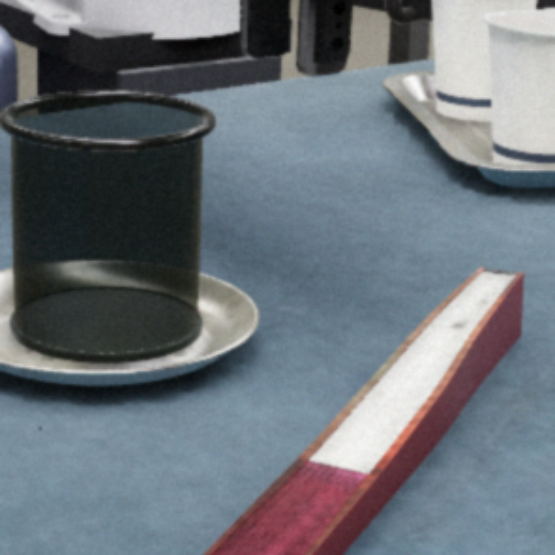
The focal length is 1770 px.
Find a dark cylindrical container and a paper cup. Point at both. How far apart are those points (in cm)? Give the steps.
Dark cylindrical container: at (104, 272), depth ≈ 72.8 cm
Paper cup: at (544, 64), depth ≈ 99.2 cm
Offset in the image plane ≈ 26.8 cm
Depth offset = 99.2 - 72.8 = 26.4 cm
Distance = √(offset in the image plane² + depth offset²) = √(26.8² + 26.4²) = 37.6 cm
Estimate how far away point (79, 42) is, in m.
1.323
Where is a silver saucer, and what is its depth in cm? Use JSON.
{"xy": [233, 317], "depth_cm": 77.8}
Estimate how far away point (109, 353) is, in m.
0.736
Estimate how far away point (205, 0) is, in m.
1.327
